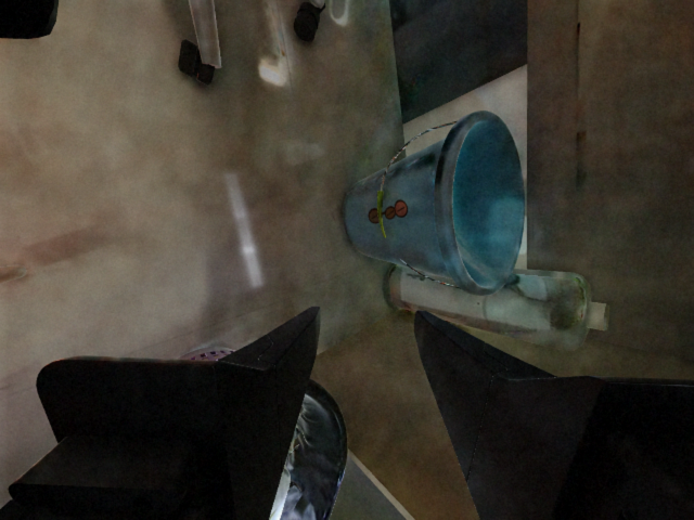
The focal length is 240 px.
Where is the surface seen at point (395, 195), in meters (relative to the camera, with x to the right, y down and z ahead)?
(0.094, -0.125, 0.471)

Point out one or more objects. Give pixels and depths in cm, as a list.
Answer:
- blue bucket (458, 176): 59.7 cm

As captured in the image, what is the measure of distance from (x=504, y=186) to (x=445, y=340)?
611mm

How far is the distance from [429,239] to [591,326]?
335 mm

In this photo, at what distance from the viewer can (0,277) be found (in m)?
0.268

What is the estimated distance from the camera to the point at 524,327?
1.601 ft

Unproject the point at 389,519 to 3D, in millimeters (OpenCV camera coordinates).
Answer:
(65, 394, 369)

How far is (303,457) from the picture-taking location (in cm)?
37.1

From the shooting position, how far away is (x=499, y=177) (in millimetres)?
553

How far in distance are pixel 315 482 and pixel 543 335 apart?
1.547 ft

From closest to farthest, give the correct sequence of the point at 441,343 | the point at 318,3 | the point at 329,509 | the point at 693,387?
the point at 693,387, the point at 441,343, the point at 329,509, the point at 318,3

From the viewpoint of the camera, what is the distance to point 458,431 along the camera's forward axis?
0.239 ft

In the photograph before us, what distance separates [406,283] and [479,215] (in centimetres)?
25.9

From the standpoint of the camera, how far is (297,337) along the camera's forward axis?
2.96 inches

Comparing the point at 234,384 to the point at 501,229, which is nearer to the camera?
the point at 234,384

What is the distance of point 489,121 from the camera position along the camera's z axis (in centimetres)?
43.6

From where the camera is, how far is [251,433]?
1.95 inches

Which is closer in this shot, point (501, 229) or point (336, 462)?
point (336, 462)
